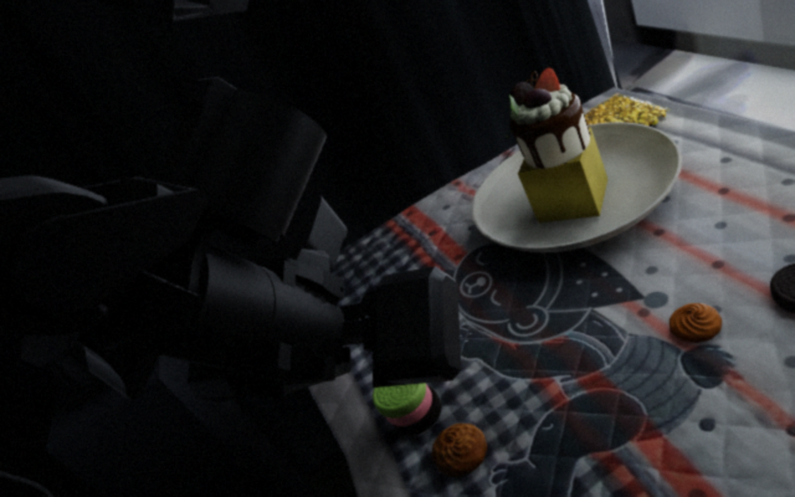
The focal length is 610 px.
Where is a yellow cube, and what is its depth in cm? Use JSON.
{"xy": [581, 183], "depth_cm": 53.6}
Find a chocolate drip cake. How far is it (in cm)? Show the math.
Location: (554, 117)
Endpoints: (514, 85), (575, 157)
Size in pixels = sqrt((575 - 514)**2 + (157 - 85)**2) = 94 px
Real size ~ 8.3 cm
Distance = focal length * real size / size in pixels = 610 * 8.3 / 94 = 53.9 cm
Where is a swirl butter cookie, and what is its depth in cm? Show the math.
Location: (463, 441)
Endpoints: (438, 470), (479, 430)
Size in pixels = sqrt((479 - 438)**2 + (470 - 430)**2) = 57 px
Real size ~ 3.9 cm
Distance = focal length * real size / size in pixels = 610 * 3.9 / 57 = 41.7 cm
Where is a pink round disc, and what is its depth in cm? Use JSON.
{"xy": [424, 409], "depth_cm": 44.9}
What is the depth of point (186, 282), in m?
0.268
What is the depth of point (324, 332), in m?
0.341
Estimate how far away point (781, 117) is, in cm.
60.4
